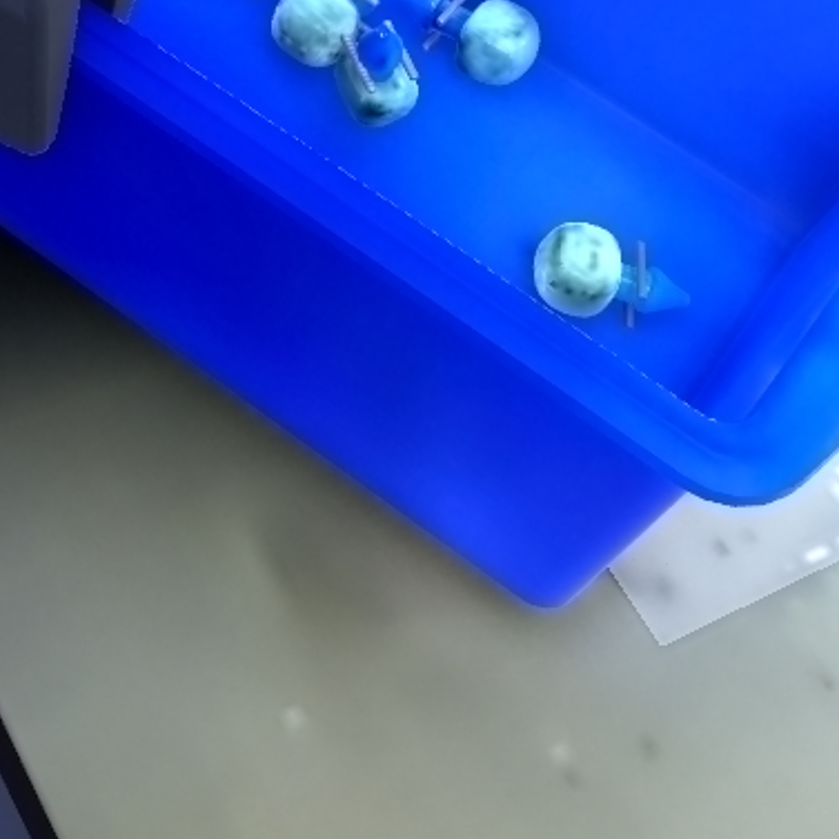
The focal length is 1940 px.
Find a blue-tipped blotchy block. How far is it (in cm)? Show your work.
Location: (573, 283)
Opposite edges: (536, 255), (687, 305)
Size in the image = √((687 - 536)² + (305 - 255)²) = 159 px
Real size ≈ 2.4 cm
Depth = focal length × real size / size in the image = 1940 × 2.4 / 159 = 29.3 cm
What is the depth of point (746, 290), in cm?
29.1
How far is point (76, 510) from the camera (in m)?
0.257
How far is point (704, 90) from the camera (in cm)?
29.6
